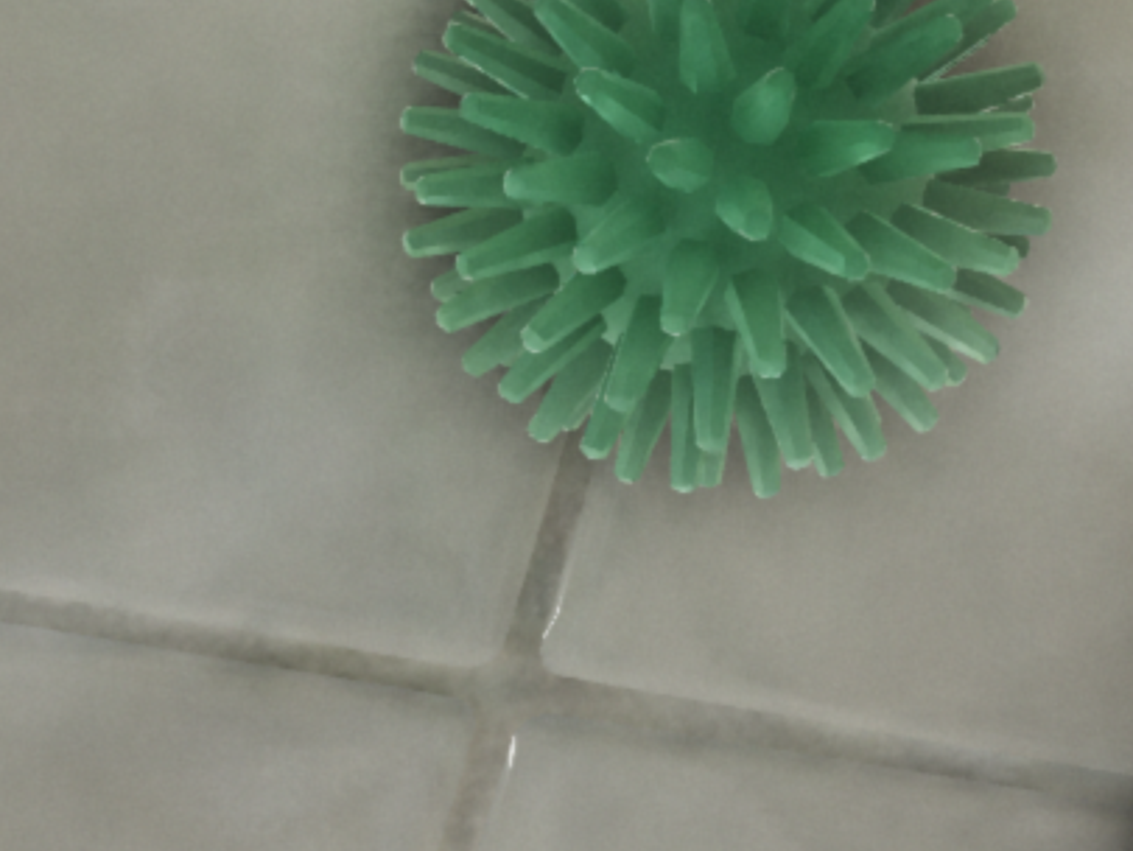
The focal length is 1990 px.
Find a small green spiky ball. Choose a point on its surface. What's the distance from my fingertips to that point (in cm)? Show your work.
Where the fingertips would meet: at (542, 459), depth ≈ 9.3 cm
Small green spiky ball: at (700, 85), depth ≈ 11.1 cm
Forward = object depth − fingertip depth = 11.1 − 9.3 = 1.8 cm
Right of the fingertips ≈ 0.8 cm
Down from the fingertips ≈ -1.9 cm
Total distance = √(forward² + right² + down²) = √(1.8² + 0.8² + (-1.9)²) = 2.7 cm
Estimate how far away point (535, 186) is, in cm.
10.9
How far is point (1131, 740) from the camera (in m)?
0.166
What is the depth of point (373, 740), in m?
0.147
